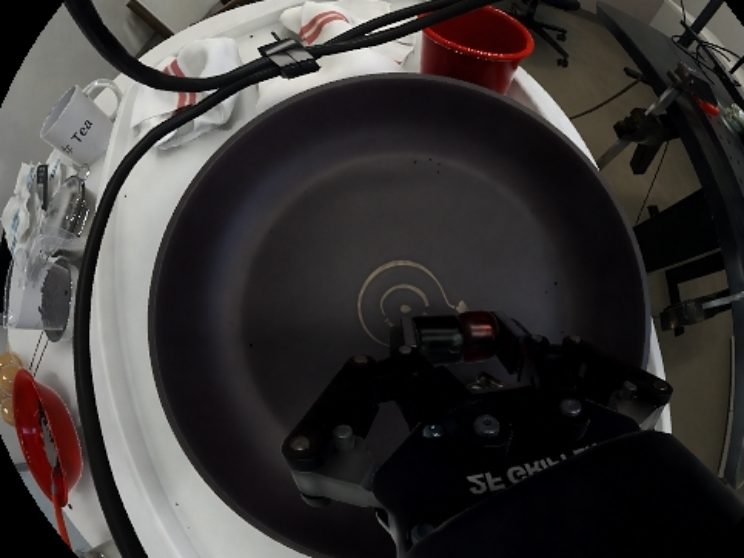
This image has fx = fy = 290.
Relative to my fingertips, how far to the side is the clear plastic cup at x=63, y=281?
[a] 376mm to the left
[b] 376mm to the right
a
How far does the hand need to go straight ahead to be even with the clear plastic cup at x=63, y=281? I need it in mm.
16mm
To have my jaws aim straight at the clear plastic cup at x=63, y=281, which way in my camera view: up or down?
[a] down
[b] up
b
